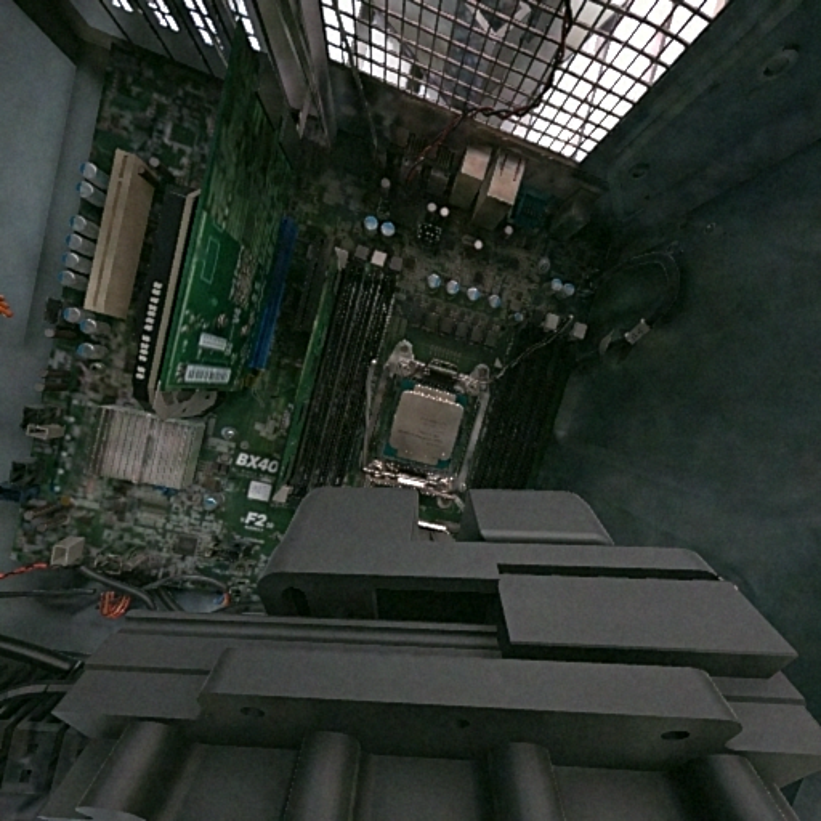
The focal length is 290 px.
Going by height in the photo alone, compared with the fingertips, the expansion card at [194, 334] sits higher.
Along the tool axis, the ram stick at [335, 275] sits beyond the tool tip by 3 inches.
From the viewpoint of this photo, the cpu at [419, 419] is 7 inches away.
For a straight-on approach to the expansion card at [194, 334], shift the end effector 4 inches to the left and 4 inches up.
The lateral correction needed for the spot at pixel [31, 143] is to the left.
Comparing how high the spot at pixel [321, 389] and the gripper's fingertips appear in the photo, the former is higher.
